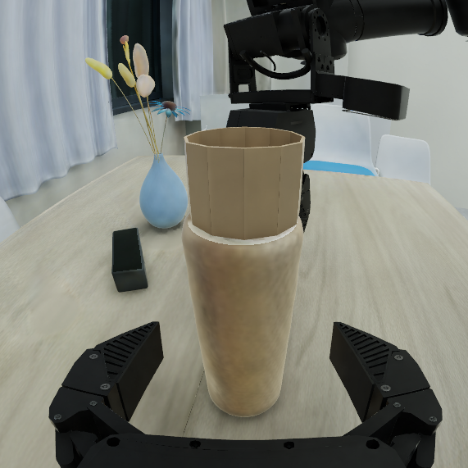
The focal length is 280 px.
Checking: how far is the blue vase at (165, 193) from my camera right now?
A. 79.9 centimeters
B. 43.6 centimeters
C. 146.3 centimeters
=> B. 43.6 centimeters
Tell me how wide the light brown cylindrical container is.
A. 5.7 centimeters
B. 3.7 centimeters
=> A. 5.7 centimeters
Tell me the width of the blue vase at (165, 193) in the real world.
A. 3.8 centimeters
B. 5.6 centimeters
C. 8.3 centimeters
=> C. 8.3 centimeters
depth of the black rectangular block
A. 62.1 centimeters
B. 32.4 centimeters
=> B. 32.4 centimeters
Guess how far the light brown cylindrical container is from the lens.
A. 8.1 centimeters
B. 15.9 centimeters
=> B. 15.9 centimeters
